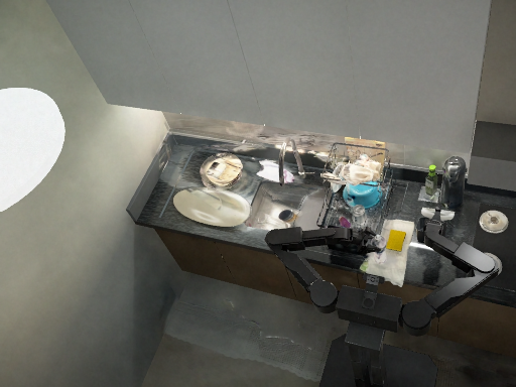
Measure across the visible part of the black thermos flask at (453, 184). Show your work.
True size ≈ 10.4 cm
Edge pixels: (442, 183), (464, 186)
Size in the image = √((464 − 442)² + (186 − 183)²) = 22 px
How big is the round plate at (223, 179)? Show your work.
True size ≈ 24.9 cm
Edge pixels: (200, 168), (240, 168)
Size in the image = 240 − 200 = 40 px
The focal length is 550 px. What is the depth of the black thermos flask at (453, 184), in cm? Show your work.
Depth = focal length × true size / size in the image = 550 × 10.4 / 22 = 260.0 cm
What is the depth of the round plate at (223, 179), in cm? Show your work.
Depth = focal length × true size / size in the image = 550 × 24.9 / 40 = 342.4 cm
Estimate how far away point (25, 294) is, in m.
2.53
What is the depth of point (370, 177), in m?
2.69
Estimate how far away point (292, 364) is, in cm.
348.7
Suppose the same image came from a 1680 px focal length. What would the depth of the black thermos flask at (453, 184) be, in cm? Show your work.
Depth = focal length × true size / size in the image = 1680 × 10.4 / 22 = 794.2 cm
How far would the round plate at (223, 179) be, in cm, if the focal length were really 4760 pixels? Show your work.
Depth = focal length × true size / size in the image = 4760 × 24.9 / 40 = 2963.1 cm
